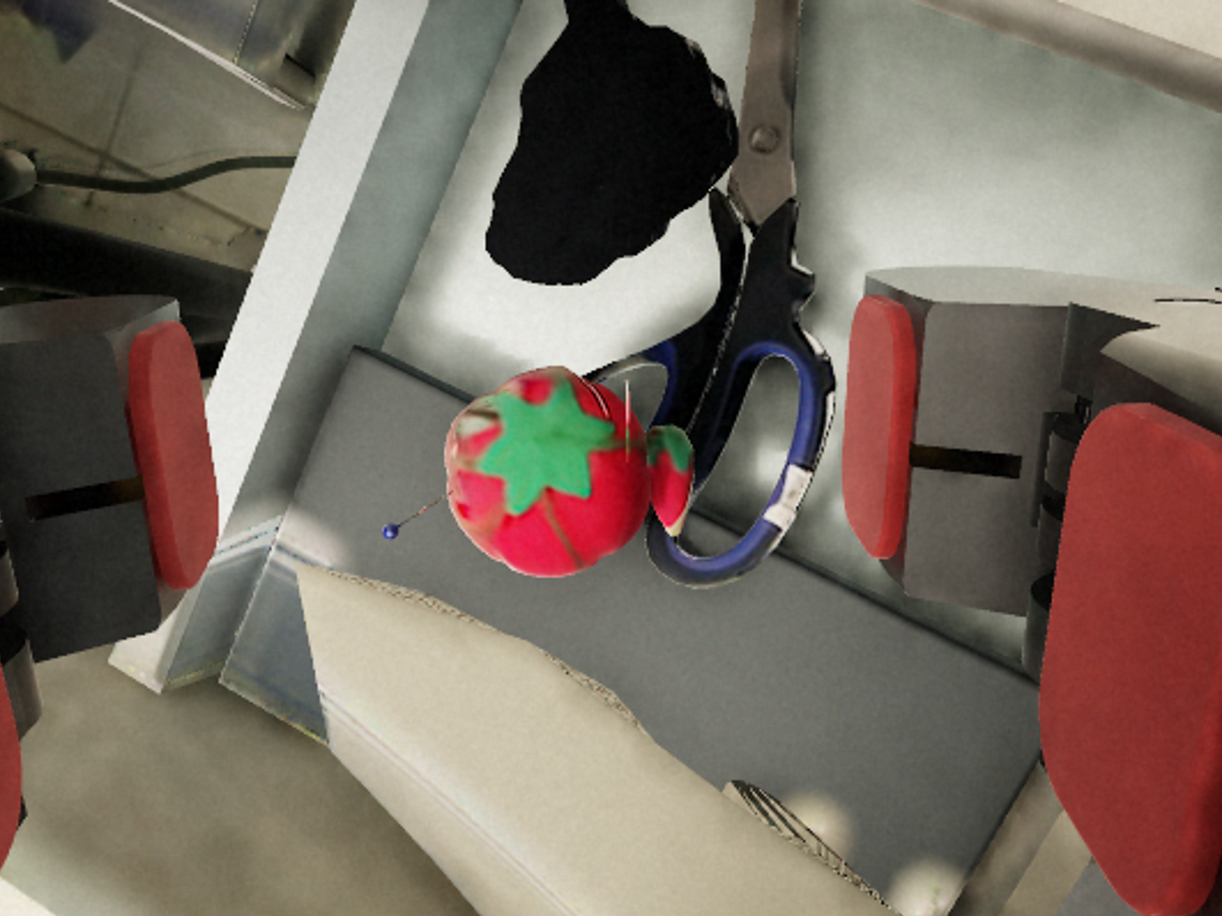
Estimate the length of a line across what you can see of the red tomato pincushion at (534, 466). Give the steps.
True span ≈ 5.8 cm
Endpoints: (446, 443), (688, 506)
Apparent span = √((688 − 446)² + (506 − 443)²) = 250 px
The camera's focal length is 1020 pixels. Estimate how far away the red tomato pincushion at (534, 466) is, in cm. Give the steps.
Distance from the camera = focal length × true span ÷ apparent span = 1020 × 5.8 ÷ 250 = 23.7 cm
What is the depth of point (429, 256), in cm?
29.9
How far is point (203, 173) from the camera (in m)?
0.557
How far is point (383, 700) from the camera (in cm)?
23.2
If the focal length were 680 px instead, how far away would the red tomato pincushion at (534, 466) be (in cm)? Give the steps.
Distance from the camera = focal length × true span ÷ apparent span = 680 × 5.8 ÷ 250 = 15.8 cm
